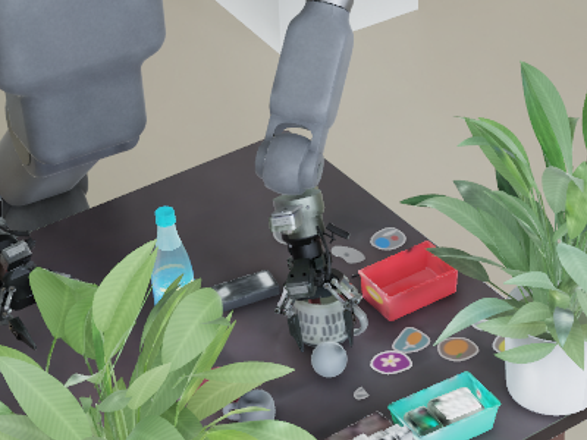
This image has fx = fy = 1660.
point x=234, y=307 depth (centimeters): 277
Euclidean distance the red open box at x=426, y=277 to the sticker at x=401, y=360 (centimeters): 22
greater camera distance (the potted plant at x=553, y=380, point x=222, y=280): point x=222, y=280
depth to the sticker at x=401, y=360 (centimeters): 264
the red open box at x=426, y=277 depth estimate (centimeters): 281
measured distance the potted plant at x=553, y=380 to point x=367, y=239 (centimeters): 56
